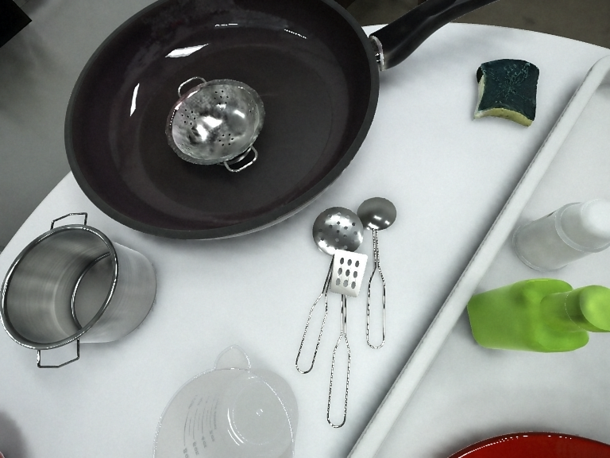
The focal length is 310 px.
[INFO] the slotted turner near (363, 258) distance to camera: 27.9 centimetres
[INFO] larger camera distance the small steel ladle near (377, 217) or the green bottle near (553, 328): the small steel ladle
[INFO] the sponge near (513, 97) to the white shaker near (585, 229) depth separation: 10.4 centimetres
